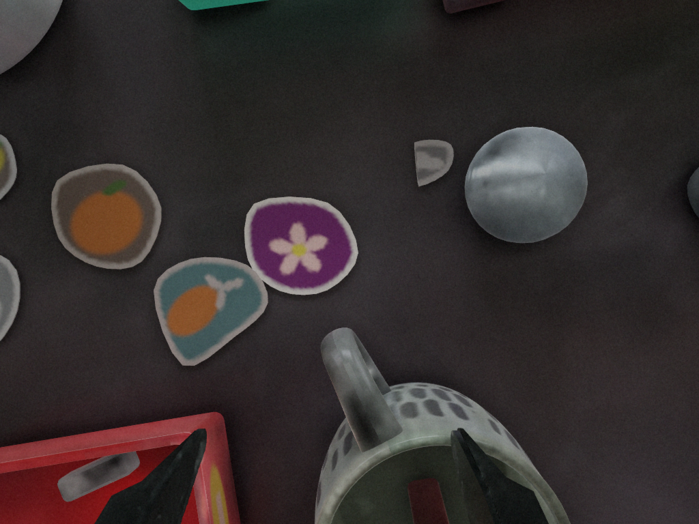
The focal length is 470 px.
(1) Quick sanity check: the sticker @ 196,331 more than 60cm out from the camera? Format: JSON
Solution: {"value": false}
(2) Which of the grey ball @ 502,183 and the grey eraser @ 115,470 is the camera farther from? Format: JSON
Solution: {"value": "grey eraser"}
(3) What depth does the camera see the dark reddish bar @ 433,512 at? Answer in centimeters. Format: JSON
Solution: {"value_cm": 22.3}
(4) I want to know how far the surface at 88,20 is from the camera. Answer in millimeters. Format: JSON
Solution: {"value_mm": 271}
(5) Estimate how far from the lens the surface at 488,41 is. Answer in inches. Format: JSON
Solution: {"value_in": 10.4}
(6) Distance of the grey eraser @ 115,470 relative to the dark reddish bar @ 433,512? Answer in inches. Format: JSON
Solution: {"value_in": 6.5}
